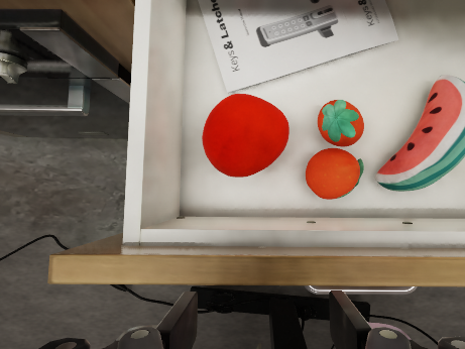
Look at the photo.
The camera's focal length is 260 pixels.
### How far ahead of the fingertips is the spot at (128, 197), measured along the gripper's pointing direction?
That'd be 6.7 cm.

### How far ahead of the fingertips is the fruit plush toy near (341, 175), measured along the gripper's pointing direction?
That'd be 11.6 cm.

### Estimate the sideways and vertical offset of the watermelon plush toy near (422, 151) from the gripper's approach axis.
It's 15.2 cm to the right and 9.7 cm up in the gripper's frame.

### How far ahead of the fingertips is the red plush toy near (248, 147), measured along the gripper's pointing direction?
That'd be 7.5 cm.

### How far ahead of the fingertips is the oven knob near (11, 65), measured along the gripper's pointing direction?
That'd be 18.8 cm.

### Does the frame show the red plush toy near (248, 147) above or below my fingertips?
In the frame, the red plush toy near (248, 147) is above the fingertips.

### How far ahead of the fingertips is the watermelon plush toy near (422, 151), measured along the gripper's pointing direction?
That'd be 11.4 cm.

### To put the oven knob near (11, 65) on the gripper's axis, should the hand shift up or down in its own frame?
To aim directly at the oven knob near (11, 65), the end effector must shift, in its own frame, up.

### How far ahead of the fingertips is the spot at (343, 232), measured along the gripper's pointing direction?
That'd be 6.8 cm.

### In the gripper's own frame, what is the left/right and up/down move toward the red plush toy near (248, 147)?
Aligning the claw with the red plush toy near (248, 147) in the gripper frame takes 1.2 cm to the left and 9.4 cm up.

